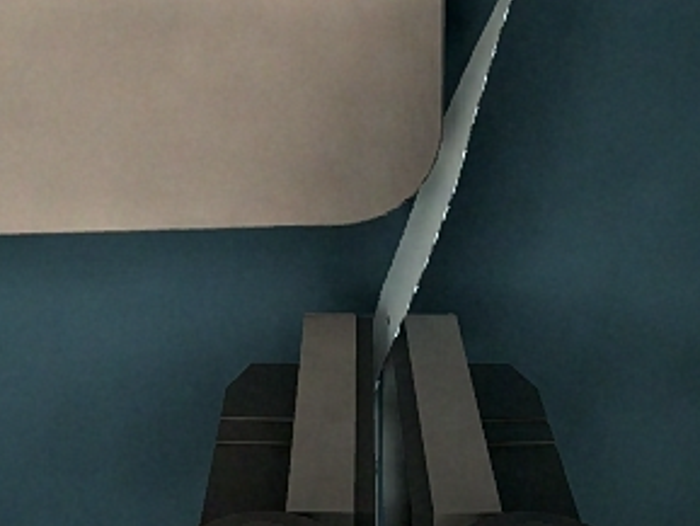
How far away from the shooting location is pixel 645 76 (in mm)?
132

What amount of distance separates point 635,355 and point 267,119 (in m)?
0.050

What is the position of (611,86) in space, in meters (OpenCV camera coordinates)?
(0.026, -0.018, 0.133)

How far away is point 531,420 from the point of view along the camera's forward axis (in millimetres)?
118

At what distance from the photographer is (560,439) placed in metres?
0.149

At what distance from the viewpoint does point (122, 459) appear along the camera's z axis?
0.489ft

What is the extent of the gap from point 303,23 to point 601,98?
0.033m

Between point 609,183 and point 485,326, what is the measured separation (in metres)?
0.020

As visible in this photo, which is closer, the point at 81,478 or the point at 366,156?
the point at 366,156

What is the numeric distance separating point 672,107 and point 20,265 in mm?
69

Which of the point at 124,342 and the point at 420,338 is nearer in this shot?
the point at 420,338

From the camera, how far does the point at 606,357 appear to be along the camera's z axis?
0.475ft

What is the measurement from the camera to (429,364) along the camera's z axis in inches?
4.65

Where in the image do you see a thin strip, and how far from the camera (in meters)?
(412, 263), 0.124 meters

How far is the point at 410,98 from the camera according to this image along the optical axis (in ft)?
0.405

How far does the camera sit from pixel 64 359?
0.144 meters

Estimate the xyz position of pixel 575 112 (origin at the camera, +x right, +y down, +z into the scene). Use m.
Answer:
(0.023, -0.015, 0.134)
